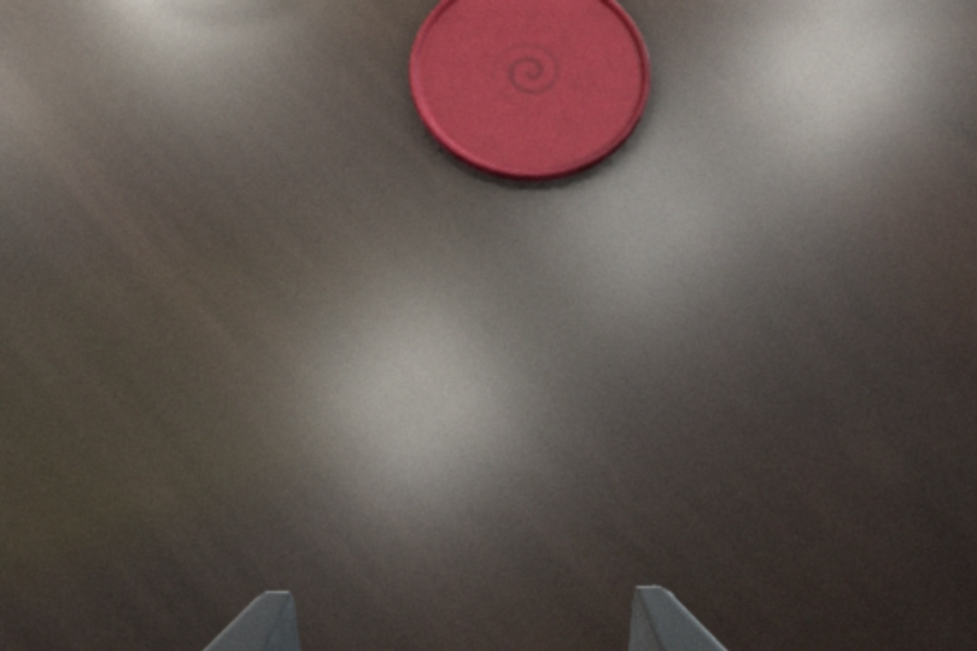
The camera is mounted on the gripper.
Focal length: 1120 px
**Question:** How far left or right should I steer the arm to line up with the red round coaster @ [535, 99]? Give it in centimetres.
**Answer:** It comes to 2.3cm right.

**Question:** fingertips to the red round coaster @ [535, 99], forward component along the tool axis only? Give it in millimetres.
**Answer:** 316mm or so.

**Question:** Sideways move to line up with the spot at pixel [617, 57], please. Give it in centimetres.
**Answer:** Just about 5.4cm right.

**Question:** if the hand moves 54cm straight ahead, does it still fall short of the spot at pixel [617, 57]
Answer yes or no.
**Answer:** No

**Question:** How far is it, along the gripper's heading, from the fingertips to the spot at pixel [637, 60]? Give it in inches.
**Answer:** Around 13.0in forward.

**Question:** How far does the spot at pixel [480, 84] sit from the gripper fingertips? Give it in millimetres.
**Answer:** 323mm from the fingertips.

